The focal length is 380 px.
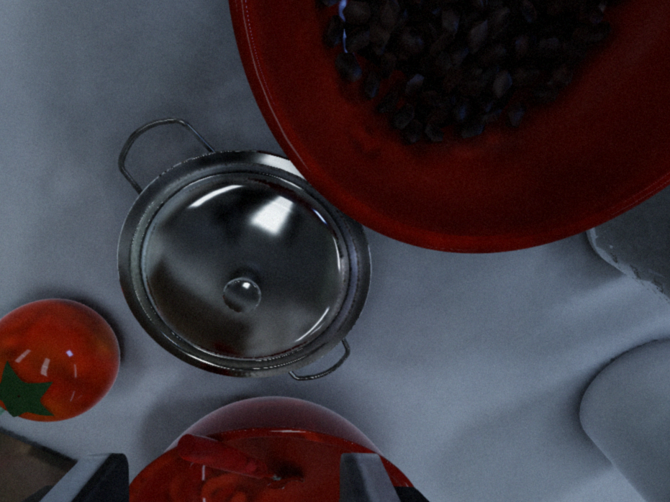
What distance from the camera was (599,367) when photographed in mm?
246

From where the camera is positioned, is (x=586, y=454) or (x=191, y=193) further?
(x=586, y=454)

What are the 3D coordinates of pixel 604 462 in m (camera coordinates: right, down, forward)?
(0.181, 0.145, 0.282)

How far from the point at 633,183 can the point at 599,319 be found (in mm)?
120

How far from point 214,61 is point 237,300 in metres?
0.099

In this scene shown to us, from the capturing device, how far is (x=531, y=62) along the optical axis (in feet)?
0.546

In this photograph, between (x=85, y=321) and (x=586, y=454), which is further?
(x=586, y=454)

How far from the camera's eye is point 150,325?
0.494 ft

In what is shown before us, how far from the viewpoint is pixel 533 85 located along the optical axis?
168 millimetres

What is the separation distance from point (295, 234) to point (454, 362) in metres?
0.144

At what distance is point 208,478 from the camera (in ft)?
0.772

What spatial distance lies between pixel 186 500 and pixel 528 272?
0.243 m

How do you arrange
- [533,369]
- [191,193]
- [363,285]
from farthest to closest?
[533,369], [363,285], [191,193]

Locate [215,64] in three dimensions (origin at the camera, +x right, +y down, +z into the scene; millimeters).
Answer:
(-50, -77, 156)

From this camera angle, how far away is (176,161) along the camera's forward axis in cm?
16.9

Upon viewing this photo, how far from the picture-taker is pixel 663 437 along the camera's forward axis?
20.7cm

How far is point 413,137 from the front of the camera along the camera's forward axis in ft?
0.534
